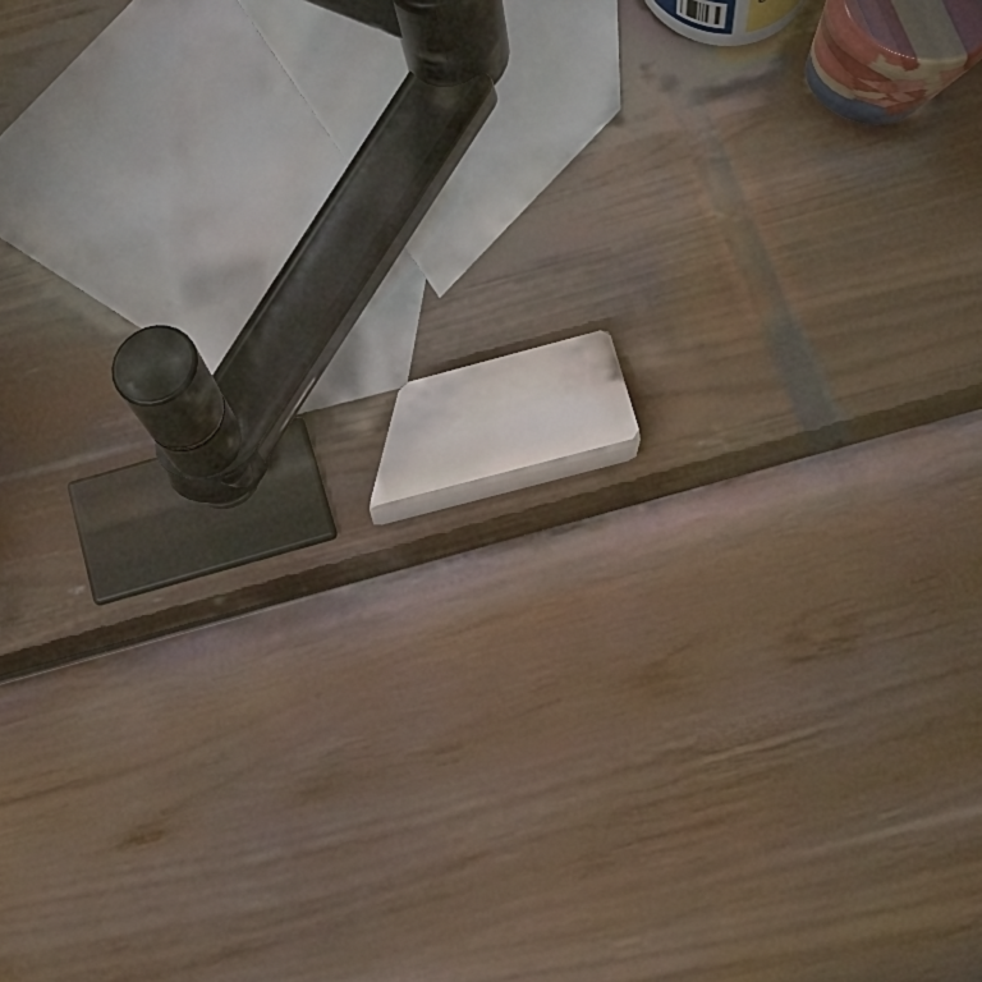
How much jaw opening does the white flat box require in m? about 0.067 m
Check the length of the white flat box. In m, please. about 0.127 m
